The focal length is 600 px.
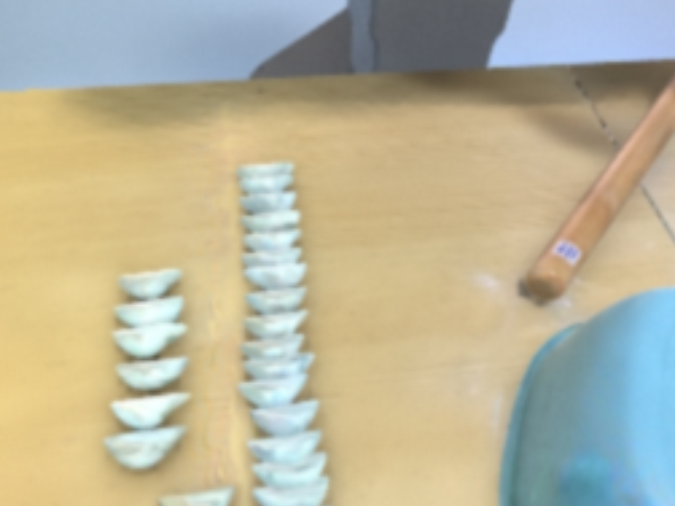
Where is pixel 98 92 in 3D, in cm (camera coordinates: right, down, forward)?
(-21.3, -14.1, 56.2)

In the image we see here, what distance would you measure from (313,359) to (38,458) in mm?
173

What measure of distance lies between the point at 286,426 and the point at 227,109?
0.319 m

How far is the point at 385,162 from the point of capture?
521 millimetres

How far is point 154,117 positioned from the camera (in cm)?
54.4

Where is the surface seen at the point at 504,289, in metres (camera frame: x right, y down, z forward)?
(0.126, 0.028, 0.439)

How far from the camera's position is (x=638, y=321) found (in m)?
0.312

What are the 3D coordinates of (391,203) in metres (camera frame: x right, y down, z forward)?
(0.046, -0.038, 0.491)

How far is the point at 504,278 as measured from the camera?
44.6 centimetres

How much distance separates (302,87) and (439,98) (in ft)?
0.428

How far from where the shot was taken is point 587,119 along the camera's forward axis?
0.572 metres

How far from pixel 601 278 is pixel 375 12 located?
1.534ft

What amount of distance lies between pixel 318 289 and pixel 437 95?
10.10 inches

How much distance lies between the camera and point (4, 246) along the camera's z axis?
0.446 m

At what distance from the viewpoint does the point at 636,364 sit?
0.960ft

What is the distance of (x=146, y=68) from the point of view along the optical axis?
5.967 ft

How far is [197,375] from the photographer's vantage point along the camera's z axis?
0.385m
